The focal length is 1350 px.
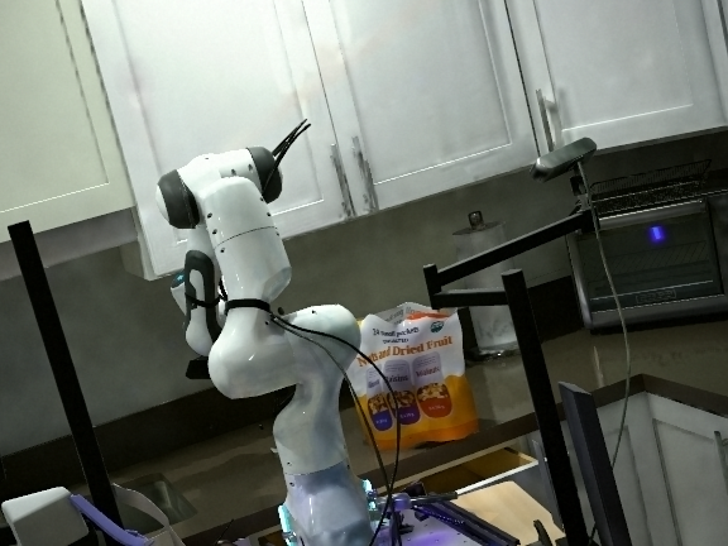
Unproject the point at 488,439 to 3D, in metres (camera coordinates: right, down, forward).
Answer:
(0.249, 0.332, 2.698)

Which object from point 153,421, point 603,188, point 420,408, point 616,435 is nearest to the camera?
point 420,408

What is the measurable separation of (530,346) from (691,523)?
1.060m

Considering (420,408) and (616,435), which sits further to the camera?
(616,435)

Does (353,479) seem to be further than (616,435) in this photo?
No

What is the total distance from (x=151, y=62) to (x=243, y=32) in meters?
0.205

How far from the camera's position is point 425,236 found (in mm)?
3304

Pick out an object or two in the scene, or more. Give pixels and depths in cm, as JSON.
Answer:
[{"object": "paper towel holder", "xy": [475, 350], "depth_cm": 323.7}]

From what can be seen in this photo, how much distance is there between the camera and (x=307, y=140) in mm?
2848

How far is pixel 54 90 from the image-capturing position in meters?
2.660

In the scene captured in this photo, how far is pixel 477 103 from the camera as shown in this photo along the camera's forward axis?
2.976 m

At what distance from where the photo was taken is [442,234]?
332.0 cm

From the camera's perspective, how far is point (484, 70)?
9.765ft

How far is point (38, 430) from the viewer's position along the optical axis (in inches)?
118.43

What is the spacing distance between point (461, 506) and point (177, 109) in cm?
100.4

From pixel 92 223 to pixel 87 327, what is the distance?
0.379m

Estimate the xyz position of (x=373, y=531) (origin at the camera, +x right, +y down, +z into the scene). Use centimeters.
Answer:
(1.5, 41.2, 214.9)

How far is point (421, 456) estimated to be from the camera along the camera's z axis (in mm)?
2649
